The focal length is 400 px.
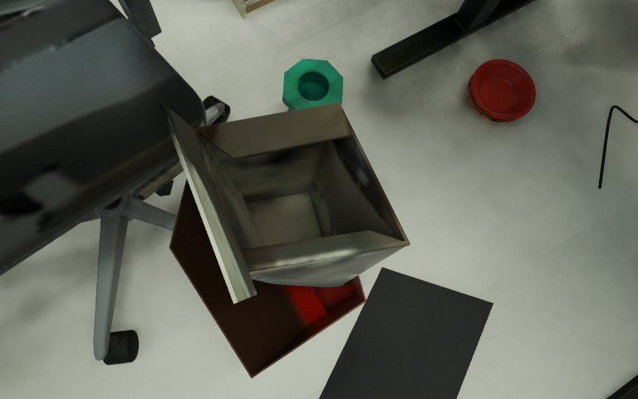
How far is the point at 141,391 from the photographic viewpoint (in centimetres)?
88.4

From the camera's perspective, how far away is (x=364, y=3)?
3.730ft

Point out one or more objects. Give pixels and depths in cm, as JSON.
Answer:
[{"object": "round red dish", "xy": [498, 81], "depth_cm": 109.3}, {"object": "open box", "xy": [298, 182], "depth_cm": 75.7}]

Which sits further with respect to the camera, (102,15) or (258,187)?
(258,187)

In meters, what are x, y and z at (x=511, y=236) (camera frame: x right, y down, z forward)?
(0.490, 0.094, 1.017)

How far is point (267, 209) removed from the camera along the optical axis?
0.828 m

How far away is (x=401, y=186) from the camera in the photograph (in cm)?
102.6

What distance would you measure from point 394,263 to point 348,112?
41.1cm

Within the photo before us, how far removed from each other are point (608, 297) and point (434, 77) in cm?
71.4

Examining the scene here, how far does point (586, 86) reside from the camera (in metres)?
1.126

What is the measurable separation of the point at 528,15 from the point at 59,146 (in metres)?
1.246

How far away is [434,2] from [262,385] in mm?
1117

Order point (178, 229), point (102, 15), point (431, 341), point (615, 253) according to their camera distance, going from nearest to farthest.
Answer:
point (102, 15) → point (178, 229) → point (431, 341) → point (615, 253)

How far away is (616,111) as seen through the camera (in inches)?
43.89

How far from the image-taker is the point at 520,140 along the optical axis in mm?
1076

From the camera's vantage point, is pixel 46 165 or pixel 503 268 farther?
pixel 503 268

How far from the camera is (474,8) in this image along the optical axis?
1.024m

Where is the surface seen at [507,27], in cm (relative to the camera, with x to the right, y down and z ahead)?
(54.5, -49.4, 115.1)
